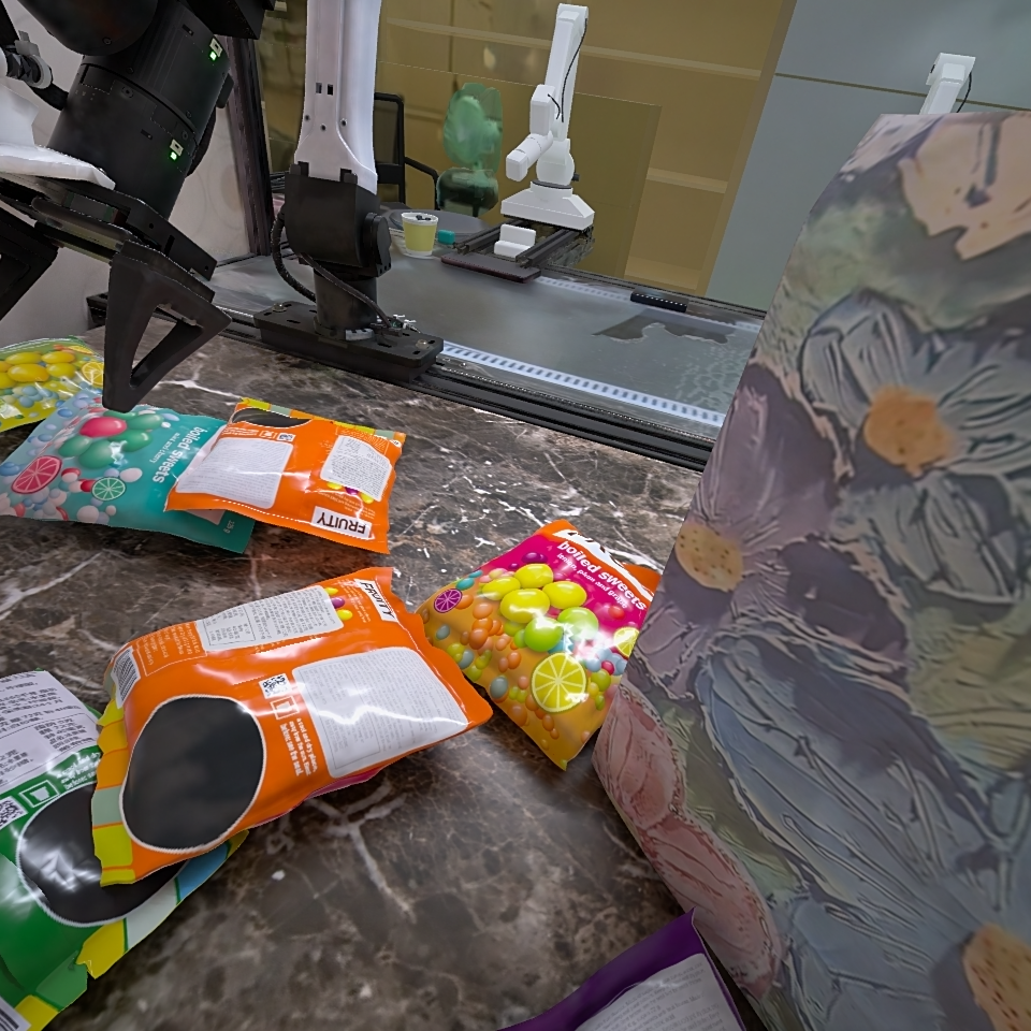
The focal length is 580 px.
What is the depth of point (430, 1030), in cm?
20.0
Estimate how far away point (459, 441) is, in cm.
51.9
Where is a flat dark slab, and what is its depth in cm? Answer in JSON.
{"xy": [484, 266], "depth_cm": 94.2}
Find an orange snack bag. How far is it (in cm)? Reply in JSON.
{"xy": [263, 454], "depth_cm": 38.1}
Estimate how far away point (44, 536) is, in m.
0.363
